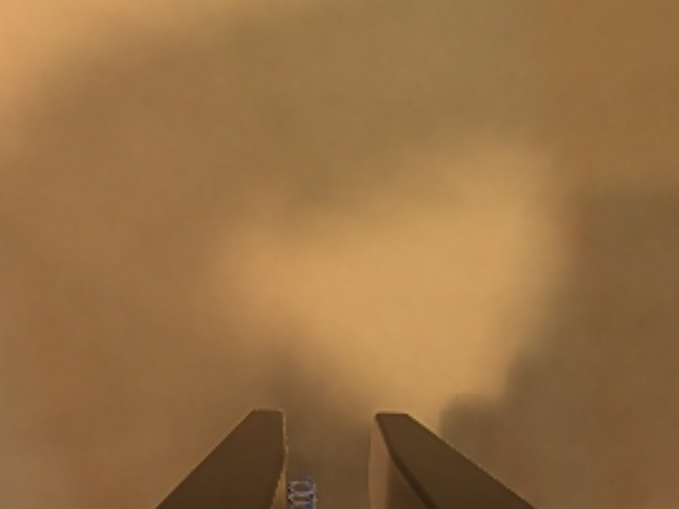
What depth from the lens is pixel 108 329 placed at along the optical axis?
134 millimetres

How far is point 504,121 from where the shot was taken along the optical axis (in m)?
0.137

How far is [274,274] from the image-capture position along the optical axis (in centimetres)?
13.7

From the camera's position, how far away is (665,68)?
140 millimetres

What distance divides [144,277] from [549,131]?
6.8 centimetres

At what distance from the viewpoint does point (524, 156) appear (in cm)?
13.9

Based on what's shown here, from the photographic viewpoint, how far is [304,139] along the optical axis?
0.430 ft

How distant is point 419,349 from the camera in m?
0.146

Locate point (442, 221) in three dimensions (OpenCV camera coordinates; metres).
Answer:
(0.016, -0.005, 0.140)

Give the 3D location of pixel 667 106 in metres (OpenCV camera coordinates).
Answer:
(0.052, -0.024, 0.142)

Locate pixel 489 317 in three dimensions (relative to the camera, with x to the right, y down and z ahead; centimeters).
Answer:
(2.5, 1.0, 14.6)

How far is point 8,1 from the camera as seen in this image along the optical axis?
0.382 ft

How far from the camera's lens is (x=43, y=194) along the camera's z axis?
0.412 ft
